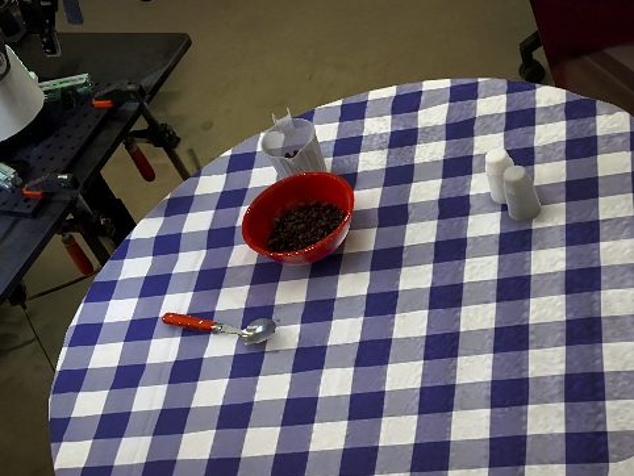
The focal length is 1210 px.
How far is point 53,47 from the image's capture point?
154.4 cm

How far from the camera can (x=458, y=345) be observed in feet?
4.868

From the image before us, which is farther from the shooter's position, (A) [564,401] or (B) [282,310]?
(B) [282,310]

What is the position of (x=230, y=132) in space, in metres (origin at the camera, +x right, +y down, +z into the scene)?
(-0.229, -0.281, 3.225)

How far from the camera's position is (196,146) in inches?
127.04

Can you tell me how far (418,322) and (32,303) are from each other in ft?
5.495

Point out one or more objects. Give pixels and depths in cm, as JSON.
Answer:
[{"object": "spoon", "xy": [262, 325], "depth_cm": 160.1}, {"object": "clear measuring cup", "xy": [297, 136], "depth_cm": 178.5}, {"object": "red bowl", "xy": [336, 193], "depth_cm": 170.7}]

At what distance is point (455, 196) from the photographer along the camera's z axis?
167.0 centimetres

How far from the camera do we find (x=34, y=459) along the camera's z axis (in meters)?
2.615

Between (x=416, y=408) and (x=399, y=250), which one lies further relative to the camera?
(x=399, y=250)

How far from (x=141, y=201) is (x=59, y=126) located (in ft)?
3.876

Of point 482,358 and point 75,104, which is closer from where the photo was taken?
point 482,358

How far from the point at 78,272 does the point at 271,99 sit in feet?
2.317

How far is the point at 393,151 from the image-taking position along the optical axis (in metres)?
1.779

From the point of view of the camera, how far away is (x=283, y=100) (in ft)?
10.664

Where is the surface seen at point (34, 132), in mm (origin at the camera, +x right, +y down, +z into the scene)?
(-456, -171, 1968)

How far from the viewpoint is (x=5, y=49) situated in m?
1.881

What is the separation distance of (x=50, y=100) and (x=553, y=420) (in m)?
1.055
